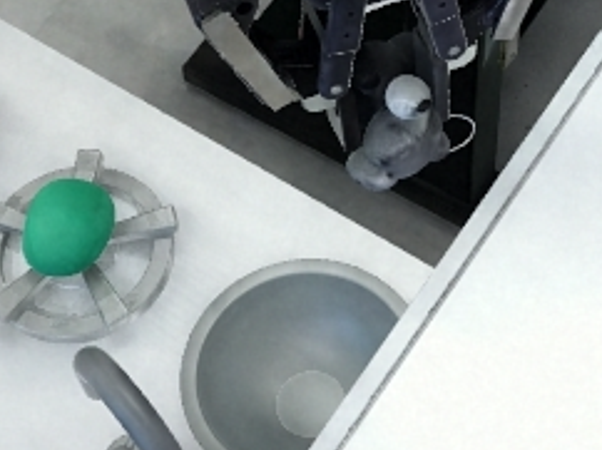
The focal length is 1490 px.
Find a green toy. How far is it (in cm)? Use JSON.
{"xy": [85, 217], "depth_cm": 97.2}
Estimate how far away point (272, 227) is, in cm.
105.0
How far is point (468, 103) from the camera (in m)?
1.362
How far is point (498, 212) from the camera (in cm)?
62.9
